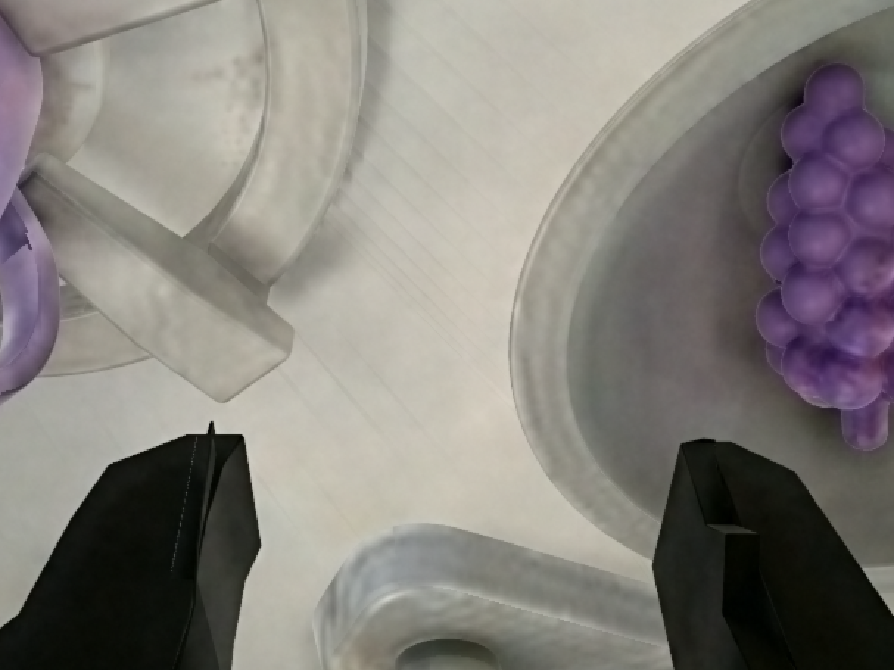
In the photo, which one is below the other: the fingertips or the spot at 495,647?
the spot at 495,647
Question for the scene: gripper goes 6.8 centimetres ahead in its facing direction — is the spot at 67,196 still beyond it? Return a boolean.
false
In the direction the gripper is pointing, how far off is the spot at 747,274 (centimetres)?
around 11.8 centimetres
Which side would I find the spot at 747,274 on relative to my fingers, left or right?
right
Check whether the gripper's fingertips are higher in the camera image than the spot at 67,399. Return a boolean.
false
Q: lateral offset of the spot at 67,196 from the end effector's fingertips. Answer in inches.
left: 2.2 inches
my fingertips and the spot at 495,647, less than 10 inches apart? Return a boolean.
true
